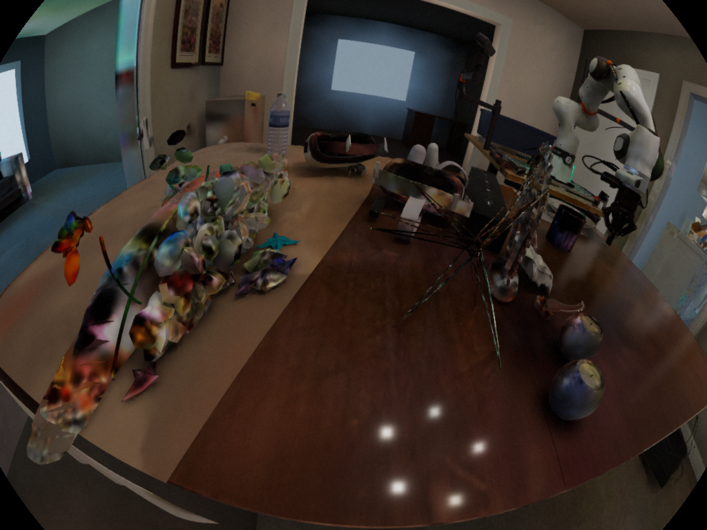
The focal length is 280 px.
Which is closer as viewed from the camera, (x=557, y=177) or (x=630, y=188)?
(x=630, y=188)

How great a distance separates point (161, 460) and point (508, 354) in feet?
1.20

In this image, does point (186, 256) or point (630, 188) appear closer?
point (186, 256)

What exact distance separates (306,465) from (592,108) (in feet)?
4.71

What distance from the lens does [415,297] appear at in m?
0.35

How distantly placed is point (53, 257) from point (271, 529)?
92.1 centimetres

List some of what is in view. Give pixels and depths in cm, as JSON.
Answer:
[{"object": "dark glossy ball", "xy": [587, 345], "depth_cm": 24.7}, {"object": "artificial flowers", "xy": [180, 303], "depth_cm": 22.1}, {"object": "spiky metallic ornament", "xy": [521, 211], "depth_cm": 17.4}, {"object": "twisted decorative sculpture", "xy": [496, 272], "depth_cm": 38.2}, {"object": "long transparent cylinder", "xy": [88, 349], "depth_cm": 17.6}, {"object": "crumpled white paper", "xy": [534, 268], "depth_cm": 38.2}]

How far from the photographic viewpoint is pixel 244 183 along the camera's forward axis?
318 mm

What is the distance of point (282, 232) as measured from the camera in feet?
1.42

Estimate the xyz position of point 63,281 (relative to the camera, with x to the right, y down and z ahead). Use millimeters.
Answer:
(-426, 24, 253)

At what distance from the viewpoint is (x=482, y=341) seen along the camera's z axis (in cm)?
30.0

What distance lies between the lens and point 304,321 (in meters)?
0.29

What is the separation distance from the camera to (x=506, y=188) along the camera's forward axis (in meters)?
0.95

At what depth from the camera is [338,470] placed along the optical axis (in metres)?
0.17

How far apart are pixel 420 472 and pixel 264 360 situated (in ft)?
0.56

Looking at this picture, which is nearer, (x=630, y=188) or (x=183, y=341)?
(x=183, y=341)

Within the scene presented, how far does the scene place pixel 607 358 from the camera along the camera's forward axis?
285 mm

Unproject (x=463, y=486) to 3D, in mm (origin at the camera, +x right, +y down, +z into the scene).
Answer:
(88, 178, 163)
